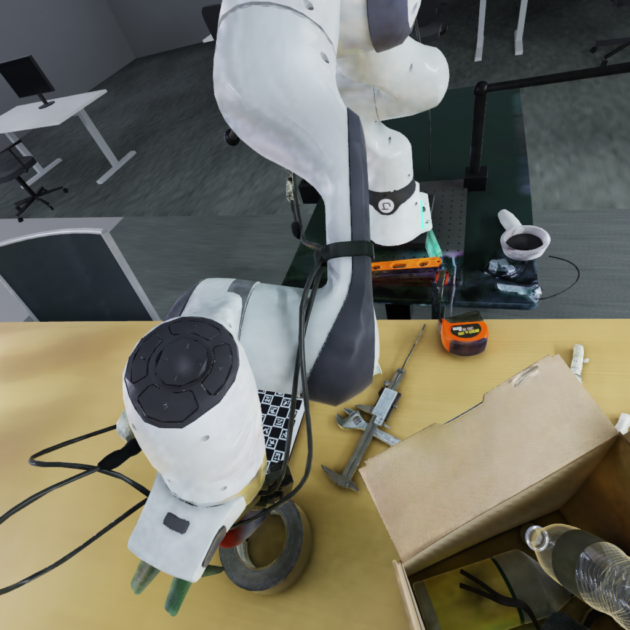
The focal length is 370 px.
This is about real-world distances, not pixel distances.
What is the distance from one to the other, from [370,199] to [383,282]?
196 millimetres

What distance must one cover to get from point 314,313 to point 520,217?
2.826 feet

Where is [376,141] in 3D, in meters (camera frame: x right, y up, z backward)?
(0.124, 0.351, -0.758)

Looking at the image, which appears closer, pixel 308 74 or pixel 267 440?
pixel 308 74

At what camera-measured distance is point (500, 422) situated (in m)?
0.35

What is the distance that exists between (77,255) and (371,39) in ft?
3.56

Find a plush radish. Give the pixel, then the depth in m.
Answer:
(176, 600), 0.458 m

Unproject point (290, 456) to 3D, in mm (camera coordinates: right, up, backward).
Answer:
(-42, -245, -645)

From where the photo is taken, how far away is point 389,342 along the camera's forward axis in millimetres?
751

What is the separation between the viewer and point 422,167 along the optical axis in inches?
47.14

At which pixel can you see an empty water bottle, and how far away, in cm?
(569, 557), 38.5 cm

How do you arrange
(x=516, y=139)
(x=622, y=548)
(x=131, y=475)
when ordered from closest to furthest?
(x=622, y=548) → (x=131, y=475) → (x=516, y=139)

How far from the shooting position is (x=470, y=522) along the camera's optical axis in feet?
1.10

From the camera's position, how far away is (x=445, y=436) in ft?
1.14

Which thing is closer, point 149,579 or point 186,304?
point 186,304

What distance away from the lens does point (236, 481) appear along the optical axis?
289mm

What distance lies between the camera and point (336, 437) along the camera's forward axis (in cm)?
64.9

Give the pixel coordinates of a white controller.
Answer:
(535, 238)

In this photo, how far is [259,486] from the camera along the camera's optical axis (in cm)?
33.6

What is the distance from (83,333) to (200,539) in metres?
0.90

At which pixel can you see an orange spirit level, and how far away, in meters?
[392, 266], 0.898 meters

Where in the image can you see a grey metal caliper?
(389, 400)
